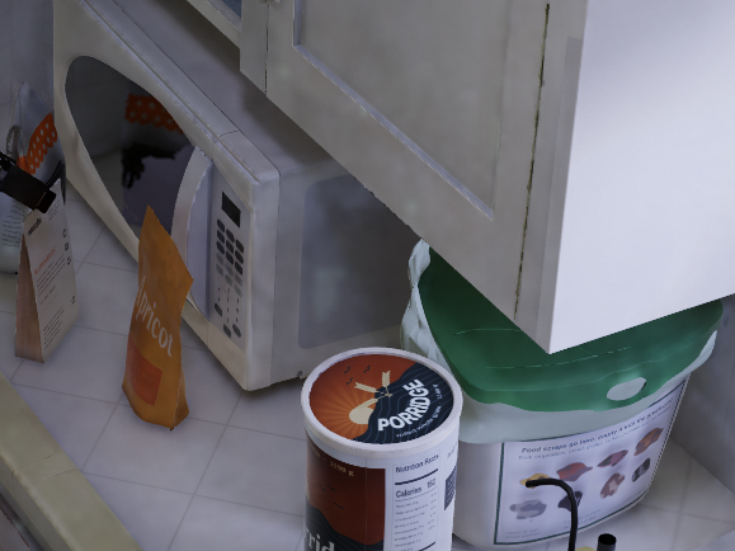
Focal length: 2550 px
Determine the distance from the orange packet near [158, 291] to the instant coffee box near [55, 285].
Roughly 0.16 metres
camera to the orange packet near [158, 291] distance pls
Roughly 2.35 metres
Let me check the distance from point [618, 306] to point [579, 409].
Roughly 0.22 metres
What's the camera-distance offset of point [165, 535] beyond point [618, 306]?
Roughly 0.31 metres
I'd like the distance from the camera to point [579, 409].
Roughly 2.16 metres
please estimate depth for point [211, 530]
Roughly 2.28 metres
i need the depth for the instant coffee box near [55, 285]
Roughly 2.47 metres
